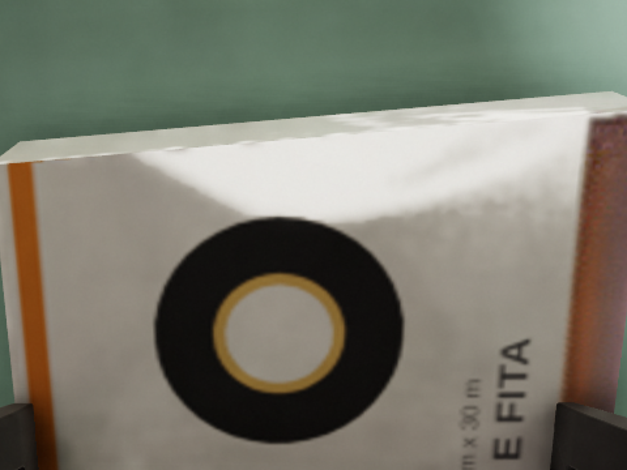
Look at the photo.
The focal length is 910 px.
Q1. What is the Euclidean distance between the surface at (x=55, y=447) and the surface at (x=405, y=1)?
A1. ~10.6 cm

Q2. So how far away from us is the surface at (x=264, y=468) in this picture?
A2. ~16.3 cm

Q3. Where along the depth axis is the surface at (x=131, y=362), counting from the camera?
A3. ~15.5 cm

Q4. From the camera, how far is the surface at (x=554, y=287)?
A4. ~15.5 cm

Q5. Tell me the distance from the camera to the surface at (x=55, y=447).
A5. ~16.0 cm

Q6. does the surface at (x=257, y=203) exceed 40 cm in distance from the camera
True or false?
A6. false

